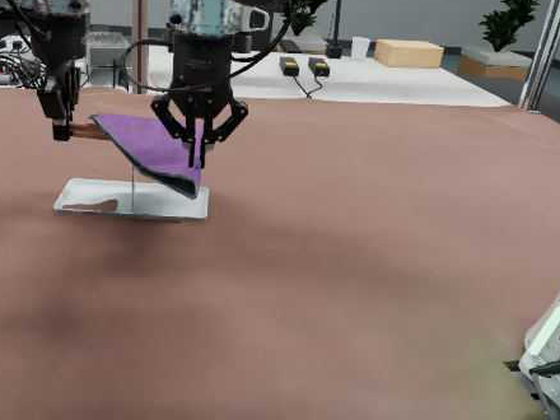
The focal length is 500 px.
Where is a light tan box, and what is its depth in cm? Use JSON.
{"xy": [388, 55], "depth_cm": 197.4}
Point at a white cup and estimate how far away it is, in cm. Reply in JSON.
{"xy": [363, 45], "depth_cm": 199.6}
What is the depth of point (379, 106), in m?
1.478
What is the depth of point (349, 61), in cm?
201.4
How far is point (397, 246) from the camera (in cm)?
79.8
